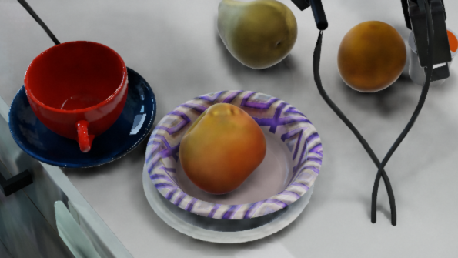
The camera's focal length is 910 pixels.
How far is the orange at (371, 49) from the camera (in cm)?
84.7
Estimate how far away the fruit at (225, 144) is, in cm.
77.6
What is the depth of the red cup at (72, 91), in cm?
83.0
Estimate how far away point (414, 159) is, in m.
0.821
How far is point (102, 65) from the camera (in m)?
0.843
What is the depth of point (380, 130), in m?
0.845
